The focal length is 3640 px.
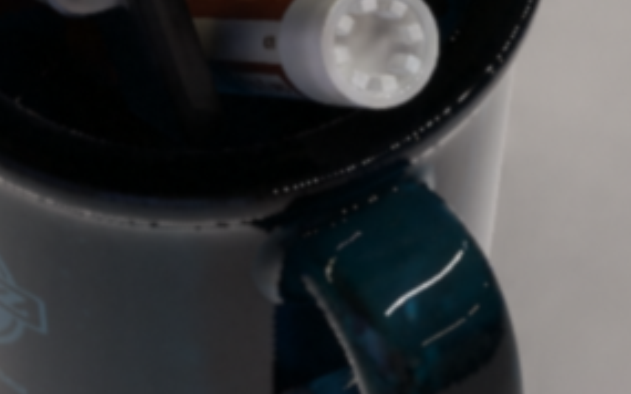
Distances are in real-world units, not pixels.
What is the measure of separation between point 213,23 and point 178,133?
2.1 centimetres

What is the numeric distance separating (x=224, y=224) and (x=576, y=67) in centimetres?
13.5

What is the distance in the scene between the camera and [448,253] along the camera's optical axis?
51.9 cm

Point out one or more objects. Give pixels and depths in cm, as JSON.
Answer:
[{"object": "marker", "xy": [377, 67], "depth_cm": 51.7}]

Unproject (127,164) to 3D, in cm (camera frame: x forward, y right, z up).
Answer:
(51.4, -2.7, 0.5)

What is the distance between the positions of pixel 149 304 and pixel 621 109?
12.5 cm

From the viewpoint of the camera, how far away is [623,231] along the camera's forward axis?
619 millimetres

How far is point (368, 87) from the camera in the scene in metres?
0.515

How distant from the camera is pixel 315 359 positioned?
56.0cm

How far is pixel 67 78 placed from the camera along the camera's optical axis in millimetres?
618

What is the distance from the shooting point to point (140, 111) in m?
0.547

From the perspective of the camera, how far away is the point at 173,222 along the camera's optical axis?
1.689 ft

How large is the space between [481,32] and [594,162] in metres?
0.103

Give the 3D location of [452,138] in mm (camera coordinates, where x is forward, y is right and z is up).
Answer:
(534, 20, 9)

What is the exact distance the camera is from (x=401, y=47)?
518 mm
